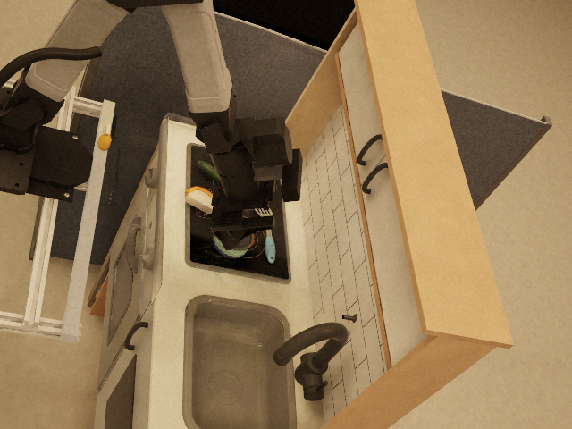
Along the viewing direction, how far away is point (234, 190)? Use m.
roughly 1.142 m
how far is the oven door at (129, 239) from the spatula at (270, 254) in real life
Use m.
roughly 0.284 m
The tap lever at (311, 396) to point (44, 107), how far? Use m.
roughly 0.581 m
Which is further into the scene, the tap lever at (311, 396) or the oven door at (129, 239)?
the oven door
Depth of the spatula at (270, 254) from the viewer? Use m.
roughly 1.297 m
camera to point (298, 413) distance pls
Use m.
roughly 1.144 m
